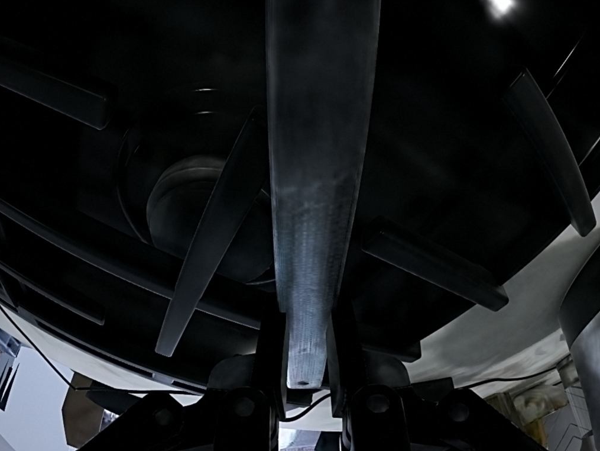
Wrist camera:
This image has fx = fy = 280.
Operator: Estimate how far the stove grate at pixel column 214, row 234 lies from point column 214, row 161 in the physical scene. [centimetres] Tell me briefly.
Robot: Close to 4.2 centimeters.
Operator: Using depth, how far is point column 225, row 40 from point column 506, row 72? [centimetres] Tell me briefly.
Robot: That's roughly 9.1 centimeters.
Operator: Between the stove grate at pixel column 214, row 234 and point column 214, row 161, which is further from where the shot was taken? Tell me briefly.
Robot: Looks like point column 214, row 161.
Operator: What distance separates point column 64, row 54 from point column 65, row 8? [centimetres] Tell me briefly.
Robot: 2.2 centimeters or so.
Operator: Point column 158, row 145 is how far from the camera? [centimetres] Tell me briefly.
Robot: Depth: 10.5 centimeters.
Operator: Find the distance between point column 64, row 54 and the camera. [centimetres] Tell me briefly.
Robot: Point column 64, row 54 sits about 7.8 centimeters away.
